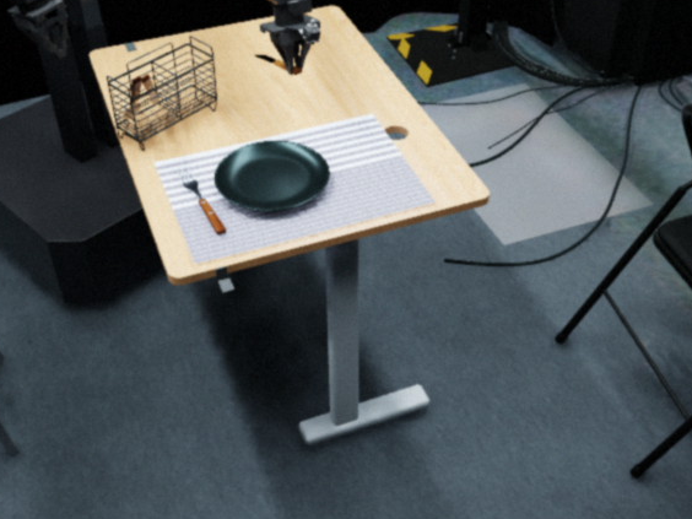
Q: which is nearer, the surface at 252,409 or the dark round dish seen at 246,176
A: The dark round dish seen at 246,176 is in front.
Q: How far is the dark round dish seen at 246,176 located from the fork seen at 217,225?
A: They're about 0.15 m apart.
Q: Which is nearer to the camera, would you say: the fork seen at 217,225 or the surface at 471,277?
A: The fork seen at 217,225, by the look of it.
